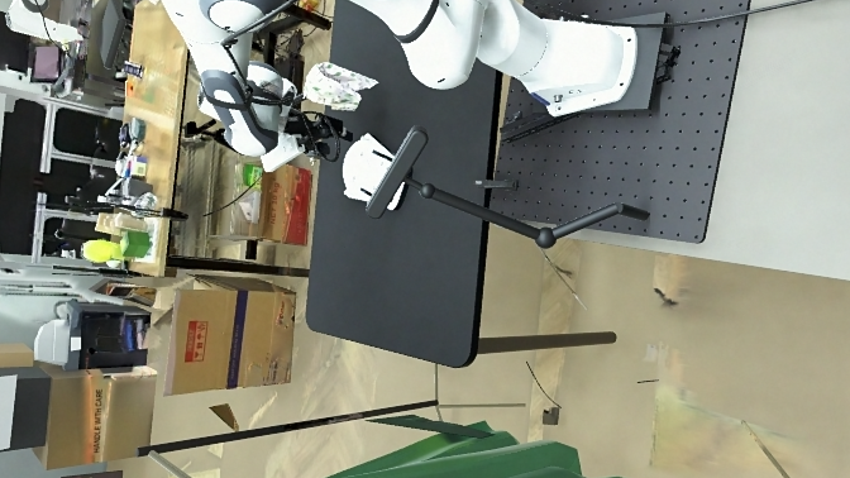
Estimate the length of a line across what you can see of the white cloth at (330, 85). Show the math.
Actual span ~ 13.9 cm
Opposite edges: (307, 76), (360, 97)
Span in pixels = sqrt((360 - 307)**2 + (97 - 76)**2) = 57 px
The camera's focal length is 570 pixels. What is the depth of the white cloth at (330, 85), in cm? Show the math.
Depth = focal length * actual span / span in pixels = 570 * 13.9 / 57 = 139.0 cm
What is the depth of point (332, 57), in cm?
180.0
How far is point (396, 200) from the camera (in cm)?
149.8
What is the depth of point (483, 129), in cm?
132.8
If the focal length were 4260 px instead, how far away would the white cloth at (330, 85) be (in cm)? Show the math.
Depth = focal length * actual span / span in pixels = 4260 * 13.9 / 57 = 1038.8 cm
